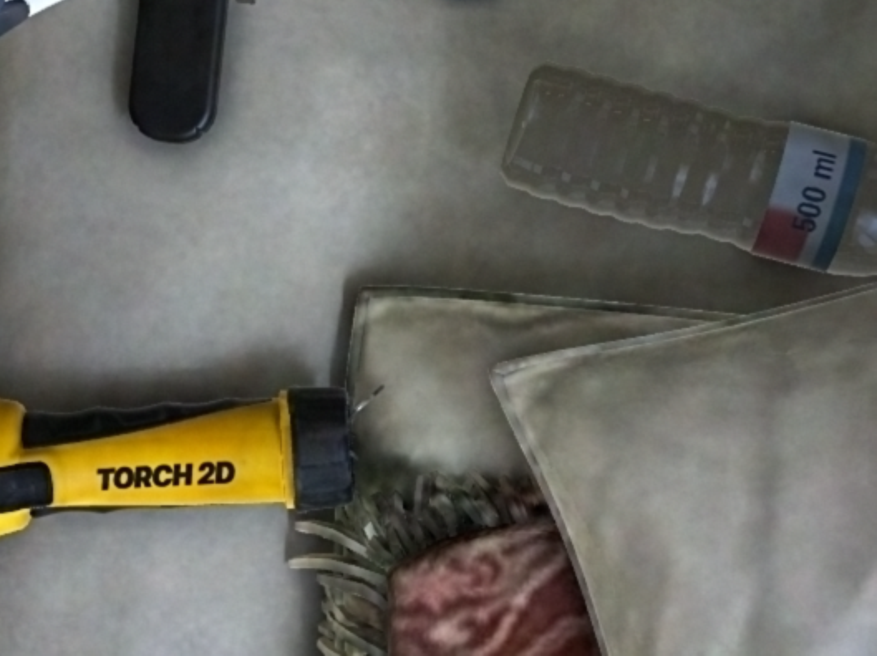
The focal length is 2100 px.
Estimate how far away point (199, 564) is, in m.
0.917
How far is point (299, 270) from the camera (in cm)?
93.2
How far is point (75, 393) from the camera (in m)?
0.920
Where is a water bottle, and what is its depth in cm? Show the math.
Location: (675, 149)
Endpoints: (685, 233), (717, 107)
Apparent span = √((717 - 685)² + (233 - 107)²) = 130 px
Actual span ≈ 5.7 cm
Depth = focal length · actual span / apparent span = 2100 · 5.7 / 130 = 92.1 cm
